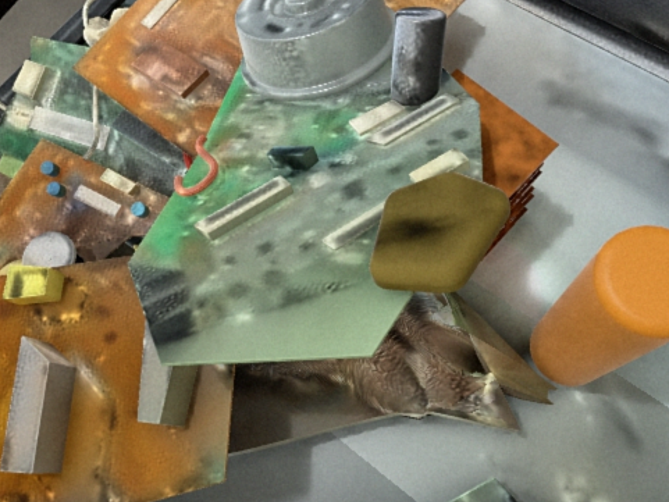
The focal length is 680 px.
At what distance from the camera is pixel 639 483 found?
350 mm

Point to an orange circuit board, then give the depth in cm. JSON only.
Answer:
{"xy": [43, 440], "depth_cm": 28.6}

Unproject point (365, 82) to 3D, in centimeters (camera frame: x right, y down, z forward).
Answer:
(1.4, -7.9, 31.9)

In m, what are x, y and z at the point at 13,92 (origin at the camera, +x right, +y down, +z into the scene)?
(-0.201, -0.100, 0.425)

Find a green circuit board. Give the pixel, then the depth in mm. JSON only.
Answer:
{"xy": [295, 205], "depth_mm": 277}

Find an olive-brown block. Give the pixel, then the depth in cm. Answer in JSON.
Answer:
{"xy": [429, 235], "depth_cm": 23.5}

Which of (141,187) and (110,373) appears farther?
(141,187)

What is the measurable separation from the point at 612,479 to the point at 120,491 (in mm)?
238

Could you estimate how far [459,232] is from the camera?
232 millimetres

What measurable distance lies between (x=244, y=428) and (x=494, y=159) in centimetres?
18.1

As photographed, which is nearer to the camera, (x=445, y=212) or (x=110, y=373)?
(x=445, y=212)

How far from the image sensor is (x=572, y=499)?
0.351 m

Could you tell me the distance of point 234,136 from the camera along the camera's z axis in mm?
318

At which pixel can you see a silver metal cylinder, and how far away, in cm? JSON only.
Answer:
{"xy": [309, 35], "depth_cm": 30.2}

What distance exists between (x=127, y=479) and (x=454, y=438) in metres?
0.168

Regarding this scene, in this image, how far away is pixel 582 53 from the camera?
0.396 metres

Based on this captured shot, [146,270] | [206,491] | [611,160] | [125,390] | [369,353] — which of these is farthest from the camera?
[611,160]

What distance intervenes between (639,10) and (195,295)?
13.98 inches

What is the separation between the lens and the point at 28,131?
413 millimetres

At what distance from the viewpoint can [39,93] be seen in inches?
16.31

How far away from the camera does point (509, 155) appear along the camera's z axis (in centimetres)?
30.7
